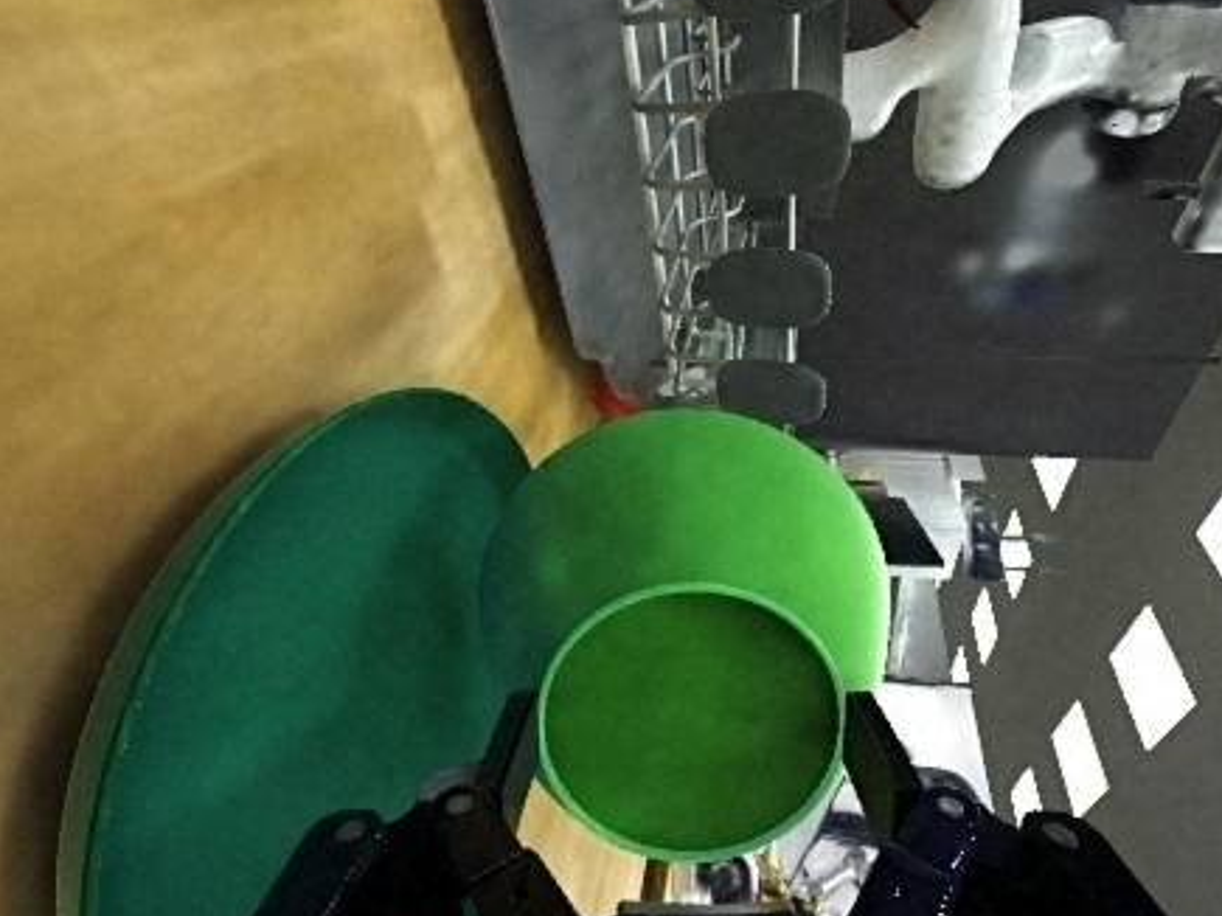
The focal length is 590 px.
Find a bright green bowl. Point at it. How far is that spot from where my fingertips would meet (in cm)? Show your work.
Where the fingertips would meet: pixel (688, 694), depth ≈ 17.3 cm
Bright green bowl: pixel (745, 549), depth ≈ 16.1 cm
Forward = object depth − fingertip depth = 16.1 − 17.3 = -1.2 cm
Right of the fingertips ≈ 1.5 cm
Down from the fingertips ≈ -4.4 cm
Total distance = √(forward² + right² + down²) = √((-1.2)² + 1.5² + (-4.4)²) = 4.8 cm
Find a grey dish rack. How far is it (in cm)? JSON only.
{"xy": [602, 158], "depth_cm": 30.5}
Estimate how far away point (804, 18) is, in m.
0.464
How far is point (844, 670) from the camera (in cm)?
16.1
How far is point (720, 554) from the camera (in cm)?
15.9
